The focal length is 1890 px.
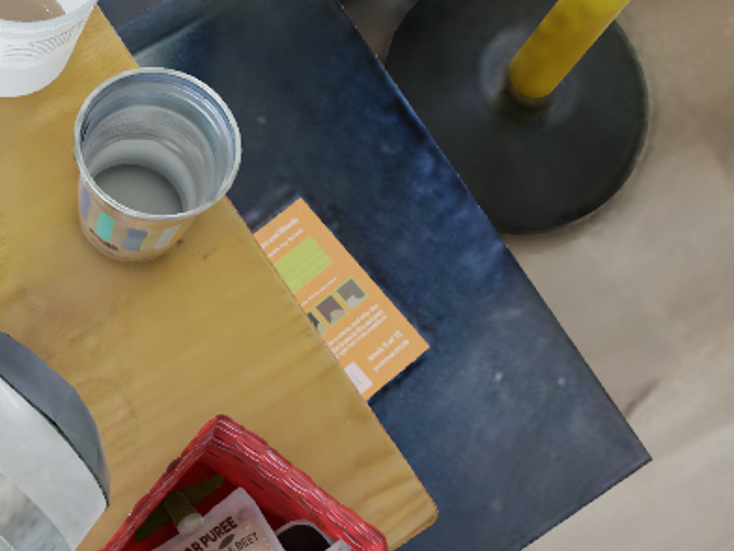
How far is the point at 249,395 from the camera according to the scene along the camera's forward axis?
1.21 m

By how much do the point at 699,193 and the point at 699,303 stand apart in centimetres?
14.8

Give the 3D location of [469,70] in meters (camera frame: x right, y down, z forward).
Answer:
(0.125, -0.251, 2.334)

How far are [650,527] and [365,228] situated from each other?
0.64m

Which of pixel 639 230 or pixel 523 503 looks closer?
pixel 523 503

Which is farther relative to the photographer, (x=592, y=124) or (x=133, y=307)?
(x=592, y=124)

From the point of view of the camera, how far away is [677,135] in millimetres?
2444

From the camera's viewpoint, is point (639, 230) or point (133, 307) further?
point (639, 230)

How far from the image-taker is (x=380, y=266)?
1844mm

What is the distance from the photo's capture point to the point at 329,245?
183.3 centimetres

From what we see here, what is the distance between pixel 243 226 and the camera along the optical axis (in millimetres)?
1244

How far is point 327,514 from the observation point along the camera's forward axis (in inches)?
44.58

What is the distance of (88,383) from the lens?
1185 millimetres

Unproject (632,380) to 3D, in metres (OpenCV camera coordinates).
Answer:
(0.323, 0.128, 2.321)

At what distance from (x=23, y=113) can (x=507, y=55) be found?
3.908 ft

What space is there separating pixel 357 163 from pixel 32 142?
26.75 inches

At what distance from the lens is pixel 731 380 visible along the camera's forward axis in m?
2.35
